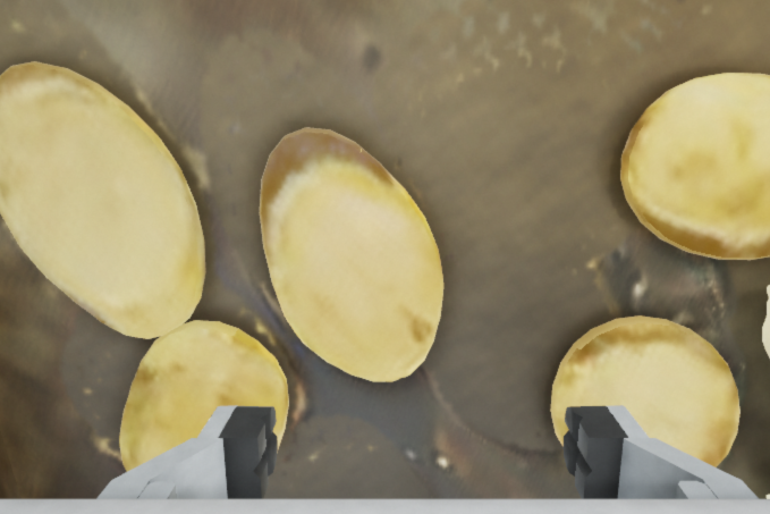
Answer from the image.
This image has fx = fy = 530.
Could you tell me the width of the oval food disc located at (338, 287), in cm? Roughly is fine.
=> The oval food disc located at (338, 287): about 7 centimeters.
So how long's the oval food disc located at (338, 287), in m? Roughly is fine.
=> That's around 0.11 meters.
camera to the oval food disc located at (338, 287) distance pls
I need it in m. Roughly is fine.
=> Somewhere near 0.21 meters.
